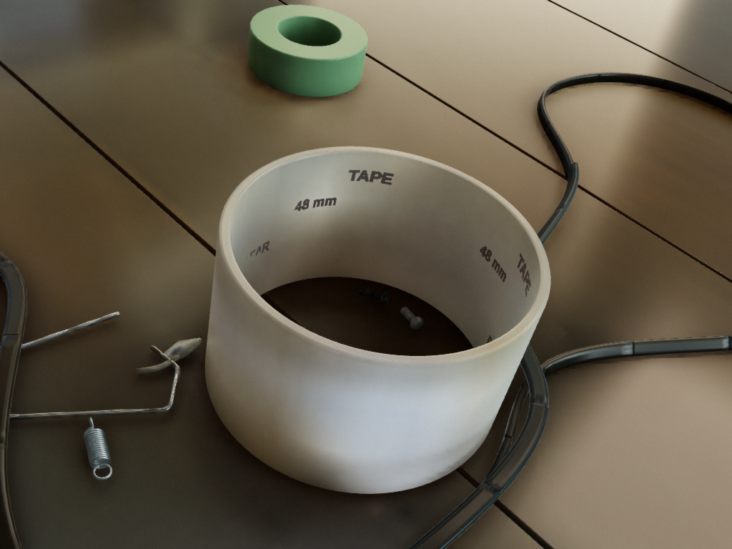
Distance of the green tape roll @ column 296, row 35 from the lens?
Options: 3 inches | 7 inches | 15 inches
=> 15 inches
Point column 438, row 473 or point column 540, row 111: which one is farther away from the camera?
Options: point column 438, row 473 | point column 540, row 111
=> point column 540, row 111
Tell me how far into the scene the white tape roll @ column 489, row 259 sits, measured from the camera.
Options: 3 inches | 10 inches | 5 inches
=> 10 inches
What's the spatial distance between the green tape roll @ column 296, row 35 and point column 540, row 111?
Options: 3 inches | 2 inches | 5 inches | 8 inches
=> 5 inches
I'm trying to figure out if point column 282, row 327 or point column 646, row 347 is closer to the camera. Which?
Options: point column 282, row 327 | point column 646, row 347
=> point column 282, row 327
